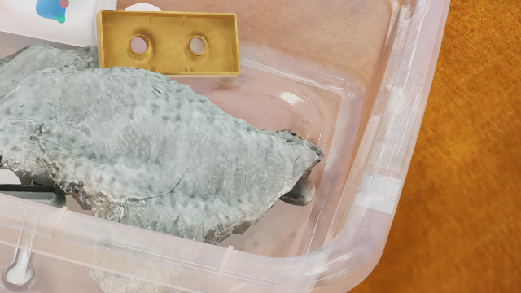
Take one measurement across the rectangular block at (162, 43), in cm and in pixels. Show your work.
Real span ≈ 9.0 cm
Edge pixels: (97, 42), (238, 46)
Span in pixels = sqrt((238 - 97)^2 + (46 - 42)^2) = 141 px
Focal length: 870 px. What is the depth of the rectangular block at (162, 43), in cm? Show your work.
Distance = focal length * real span / span in pixels = 870 * 9.0 / 141 = 55.5 cm
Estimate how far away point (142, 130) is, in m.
0.457
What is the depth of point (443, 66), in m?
0.581
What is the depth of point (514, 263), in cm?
51.4
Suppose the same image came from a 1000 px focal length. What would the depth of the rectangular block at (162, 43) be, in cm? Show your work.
Distance = focal length * real span / span in pixels = 1000 * 9.0 / 141 = 63.8 cm
